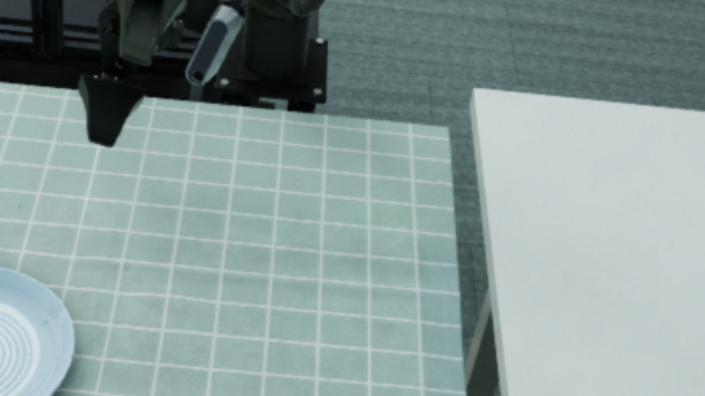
### Under 0.5 m from the camera, point 529,344? Write 1 for yes and 0 for no.
0

### Tell me the distance from the viewpoint to point 323,234.
1.24 m

### depth from camera for point 599,118
1.43 m

### Point 31,269 closer than 0.8 m to the lens? Write 1 for yes and 0 for no.
0

### Point 665,116 is how far from the camera?
1.45 m

### If I'm looking through this camera, how far away is point 294,82?
1.39 m

